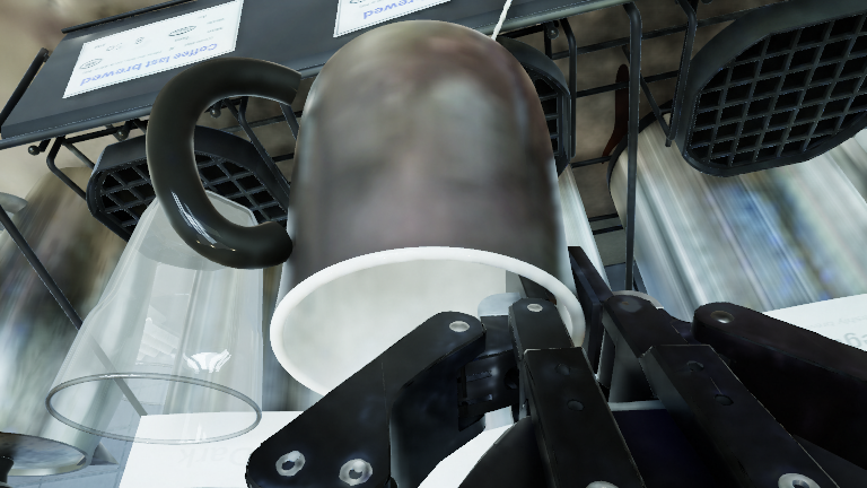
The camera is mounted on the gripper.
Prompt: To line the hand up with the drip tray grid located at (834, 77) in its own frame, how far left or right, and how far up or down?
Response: Right 173 mm, up 50 mm

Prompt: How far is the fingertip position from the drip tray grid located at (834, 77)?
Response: ~223 mm

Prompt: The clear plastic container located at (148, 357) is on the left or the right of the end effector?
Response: Left

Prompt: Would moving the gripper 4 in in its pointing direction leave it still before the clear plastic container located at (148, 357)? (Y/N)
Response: N

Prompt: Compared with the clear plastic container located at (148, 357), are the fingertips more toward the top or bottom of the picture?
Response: Top

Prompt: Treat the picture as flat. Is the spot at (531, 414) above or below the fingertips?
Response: Below

